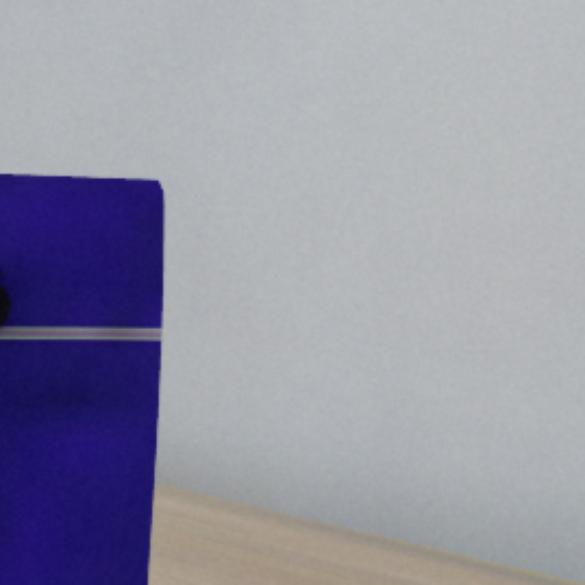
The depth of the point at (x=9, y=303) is 35.3 centimeters.
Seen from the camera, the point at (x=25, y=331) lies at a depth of 35.3 centimeters.
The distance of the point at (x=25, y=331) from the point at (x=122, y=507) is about 5.3 centimeters.
